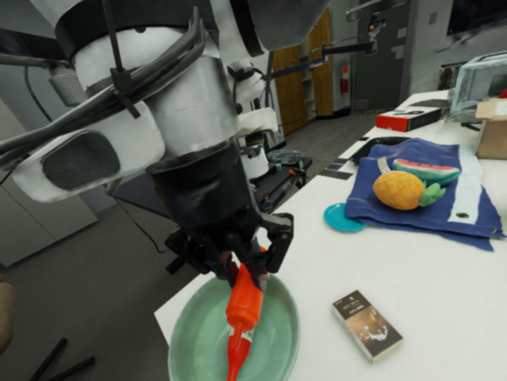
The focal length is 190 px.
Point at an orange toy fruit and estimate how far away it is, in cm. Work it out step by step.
Position in the image: (388, 188)
Edge pixels: (395, 208), (412, 174)
Apparent size = sqrt((412 - 395)**2 + (208 - 174)**2) = 38 px
Actual size ~ 7.9 cm
Distance = focal length * actual size / apparent size = 190 * 7.9 / 38 = 39.5 cm
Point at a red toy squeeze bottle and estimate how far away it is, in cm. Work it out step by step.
Position in the image: (245, 307)
Edge pixels: (228, 302), (259, 312)
Apparent size = sqrt((259 - 228)**2 + (312 - 302)**2) = 33 px
Actual size ~ 3.3 cm
Distance = focal length * actual size / apparent size = 190 * 3.3 / 33 = 19.0 cm
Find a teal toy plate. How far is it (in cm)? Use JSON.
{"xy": [345, 223], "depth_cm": 45.5}
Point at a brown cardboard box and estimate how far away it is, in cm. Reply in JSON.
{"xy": [498, 133], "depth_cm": 50.0}
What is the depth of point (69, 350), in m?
1.18
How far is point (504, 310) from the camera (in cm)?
25.9
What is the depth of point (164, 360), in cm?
100.7
